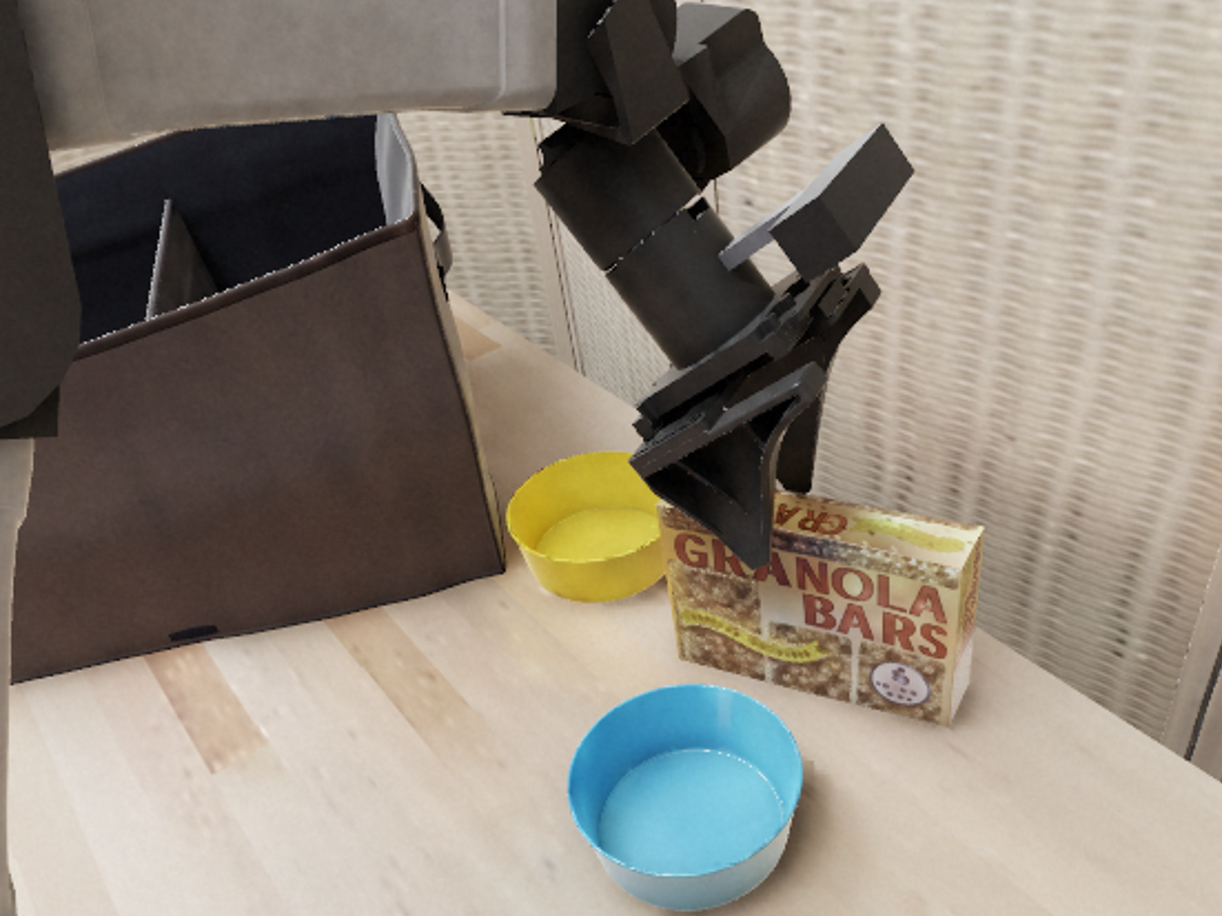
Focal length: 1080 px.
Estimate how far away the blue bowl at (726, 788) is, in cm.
54.2
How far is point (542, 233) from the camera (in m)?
1.19
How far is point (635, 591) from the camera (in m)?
0.69
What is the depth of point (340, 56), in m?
0.34
